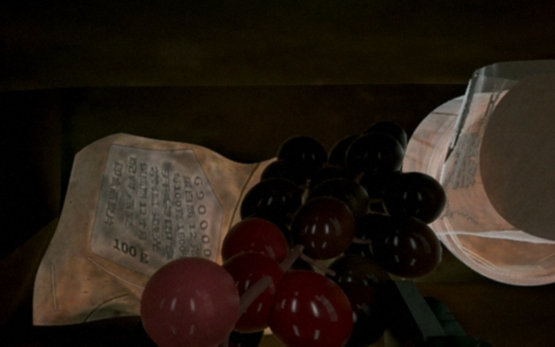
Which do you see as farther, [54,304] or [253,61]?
[54,304]

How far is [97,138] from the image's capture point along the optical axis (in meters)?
0.30

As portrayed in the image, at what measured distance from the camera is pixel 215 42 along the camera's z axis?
0.300 ft

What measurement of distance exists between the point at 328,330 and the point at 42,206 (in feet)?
0.50

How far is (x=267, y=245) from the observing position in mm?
143

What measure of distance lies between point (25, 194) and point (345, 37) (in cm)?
16.1

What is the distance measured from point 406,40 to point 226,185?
17.3cm

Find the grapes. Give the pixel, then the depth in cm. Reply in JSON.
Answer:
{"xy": [257, 261], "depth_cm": 12.5}

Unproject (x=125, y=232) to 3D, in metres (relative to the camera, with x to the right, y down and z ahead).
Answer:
(-0.070, 0.027, 0.244)

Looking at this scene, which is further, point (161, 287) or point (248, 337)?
point (248, 337)

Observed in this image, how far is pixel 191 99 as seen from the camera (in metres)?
0.29

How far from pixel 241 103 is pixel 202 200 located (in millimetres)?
64

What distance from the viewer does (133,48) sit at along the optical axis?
86 mm

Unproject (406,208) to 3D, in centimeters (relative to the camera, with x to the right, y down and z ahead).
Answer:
(4.2, 1.1, 17.3)

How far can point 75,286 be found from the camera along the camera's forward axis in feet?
0.81

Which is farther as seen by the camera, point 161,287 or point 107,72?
point 107,72

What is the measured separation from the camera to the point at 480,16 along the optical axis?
90 millimetres

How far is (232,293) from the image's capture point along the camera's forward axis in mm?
105
